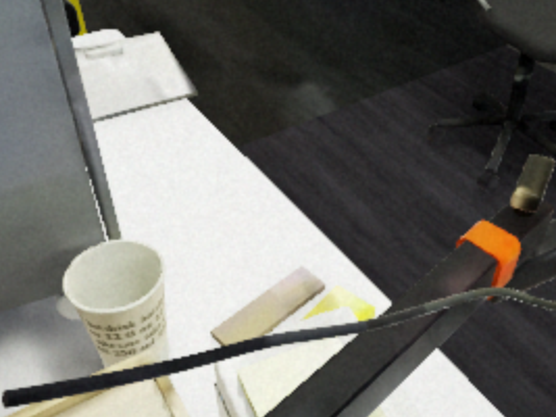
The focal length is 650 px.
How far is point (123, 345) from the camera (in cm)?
56.6
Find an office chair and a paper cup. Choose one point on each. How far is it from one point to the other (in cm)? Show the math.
Office chair: pixel (550, 34), depth ~ 167.8 cm
Paper cup: pixel (138, 320), depth ~ 55.0 cm
Offset across the image ~ 85.2 cm
Depth offset = 167.8 - 55.0 = 112.8 cm
Total distance = sqrt(offset across the image**2 + depth offset**2) = sqrt(85.2**2 + 112.8**2) = 141.4 cm
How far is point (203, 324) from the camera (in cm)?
66.9
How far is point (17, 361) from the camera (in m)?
0.622
